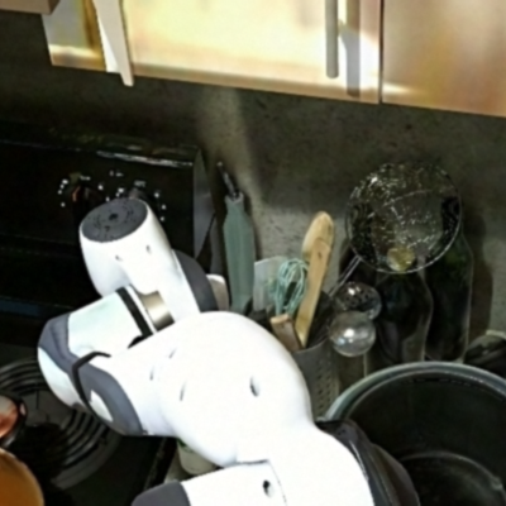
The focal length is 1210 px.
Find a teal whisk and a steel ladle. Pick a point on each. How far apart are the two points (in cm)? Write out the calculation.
Teal whisk: pixel (292, 309), depth ≈ 152.3 cm
Steel ladle: pixel (347, 334), depth ≈ 145.7 cm
Gap in the image plane ≈ 7.4 cm
Depth gap = 152.3 − 145.7 = 6.6 cm
Total distance = √(gap in the image plane² + depth gap²) = √(7.4² + 6.6²) = 9.9 cm
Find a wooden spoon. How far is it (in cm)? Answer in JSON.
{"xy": [314, 268], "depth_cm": 147.2}
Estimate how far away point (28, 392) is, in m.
1.616
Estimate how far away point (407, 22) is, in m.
1.088
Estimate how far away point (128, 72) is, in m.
1.183
